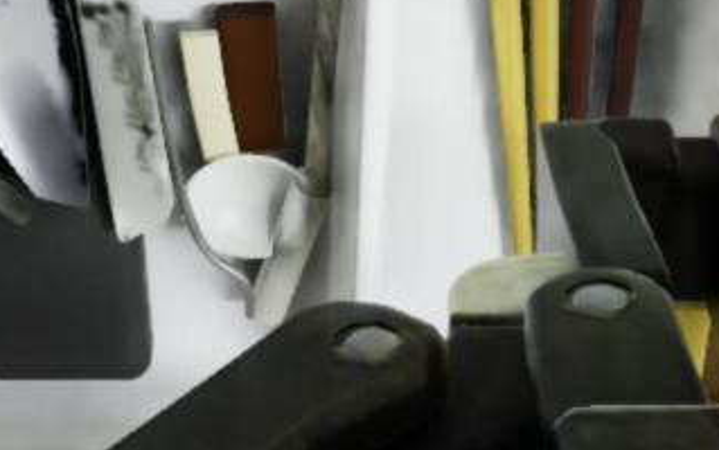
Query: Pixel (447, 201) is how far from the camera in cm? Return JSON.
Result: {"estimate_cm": 46.1}
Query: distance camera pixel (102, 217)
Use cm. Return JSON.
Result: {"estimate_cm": 43.3}
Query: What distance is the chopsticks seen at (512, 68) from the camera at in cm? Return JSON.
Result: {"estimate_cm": 41.6}
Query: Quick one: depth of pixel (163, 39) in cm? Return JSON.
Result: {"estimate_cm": 42.0}
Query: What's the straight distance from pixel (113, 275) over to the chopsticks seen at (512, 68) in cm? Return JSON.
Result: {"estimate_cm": 13.0}
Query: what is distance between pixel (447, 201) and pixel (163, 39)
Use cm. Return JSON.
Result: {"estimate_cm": 10.0}
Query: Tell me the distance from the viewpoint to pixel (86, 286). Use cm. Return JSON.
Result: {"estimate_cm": 45.1}
